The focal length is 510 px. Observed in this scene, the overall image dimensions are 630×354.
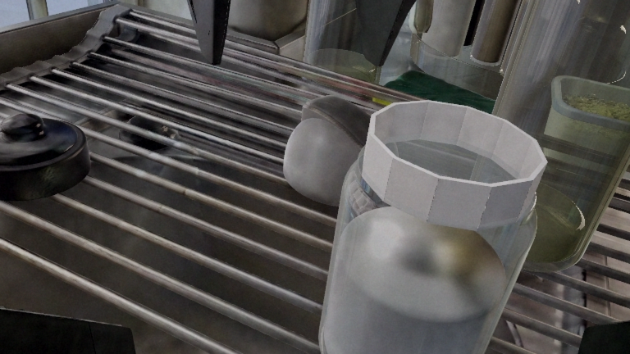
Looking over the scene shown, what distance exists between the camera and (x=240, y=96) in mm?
393

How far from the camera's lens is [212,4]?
189 mm

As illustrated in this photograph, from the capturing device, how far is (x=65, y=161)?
0.886ft

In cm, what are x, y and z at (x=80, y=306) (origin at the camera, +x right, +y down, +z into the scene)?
(-17.0, 9.4, 37.1)

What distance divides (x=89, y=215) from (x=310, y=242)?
11.6 cm

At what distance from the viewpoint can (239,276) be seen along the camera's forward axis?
0.779 feet

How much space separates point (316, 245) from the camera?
0.264m

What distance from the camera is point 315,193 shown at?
0.954 ft

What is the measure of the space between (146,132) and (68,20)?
7.33 inches

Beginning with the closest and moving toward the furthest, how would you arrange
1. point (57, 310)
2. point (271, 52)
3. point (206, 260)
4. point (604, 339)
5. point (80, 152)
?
1. point (604, 339)
2. point (206, 260)
3. point (80, 152)
4. point (57, 310)
5. point (271, 52)

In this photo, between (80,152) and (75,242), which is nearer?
(75,242)

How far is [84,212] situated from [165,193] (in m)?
0.099

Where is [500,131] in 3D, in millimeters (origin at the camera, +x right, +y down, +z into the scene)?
(64, -16, 174)

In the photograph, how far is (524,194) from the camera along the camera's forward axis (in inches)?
5.61

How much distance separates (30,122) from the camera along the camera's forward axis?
0.887ft

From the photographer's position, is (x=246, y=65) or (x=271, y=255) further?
(x=246, y=65)

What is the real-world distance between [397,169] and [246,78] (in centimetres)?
28.3
